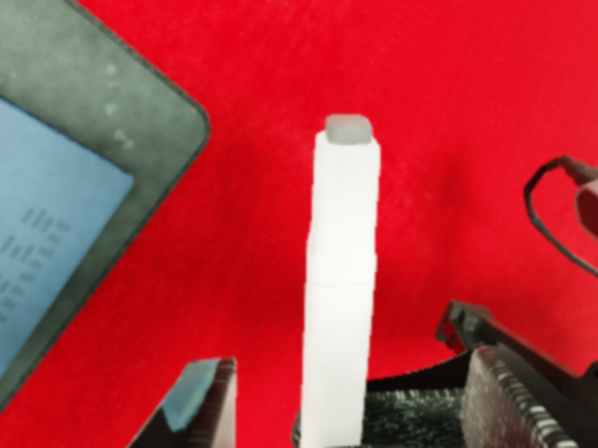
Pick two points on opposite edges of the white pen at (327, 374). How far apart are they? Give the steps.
Physical size ≈ 1.6 cm
Edges: (302, 373), (365, 376)
Size in pixels = √((365 − 302)² + (376 − 373)²) = 63 px
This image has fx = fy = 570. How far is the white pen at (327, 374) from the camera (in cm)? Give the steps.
Depth = focal length × physical size ÷ size in pixels = 570 × 1.6 ÷ 63 = 14.5 cm
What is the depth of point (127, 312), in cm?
28.1
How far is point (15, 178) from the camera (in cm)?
22.1
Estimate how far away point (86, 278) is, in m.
0.264
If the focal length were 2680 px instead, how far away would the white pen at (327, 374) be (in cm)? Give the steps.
Depth = focal length × physical size ÷ size in pixels = 2680 × 1.6 ÷ 63 = 68.1 cm
